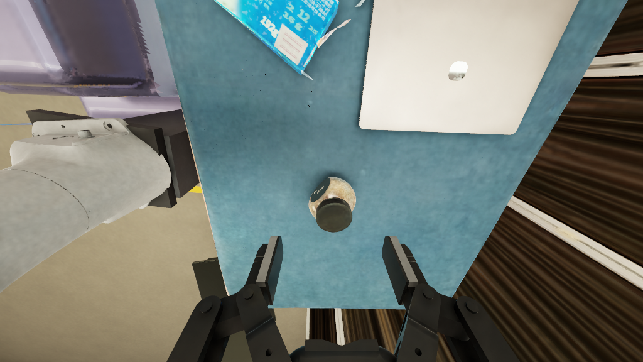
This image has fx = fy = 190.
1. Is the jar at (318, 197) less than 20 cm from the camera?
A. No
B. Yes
A. No
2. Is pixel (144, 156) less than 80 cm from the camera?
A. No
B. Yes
B. Yes
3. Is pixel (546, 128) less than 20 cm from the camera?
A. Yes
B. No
B. No
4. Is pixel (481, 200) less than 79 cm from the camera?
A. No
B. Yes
B. Yes
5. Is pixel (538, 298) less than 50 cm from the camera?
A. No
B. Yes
A. No
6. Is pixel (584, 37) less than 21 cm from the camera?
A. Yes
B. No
B. No
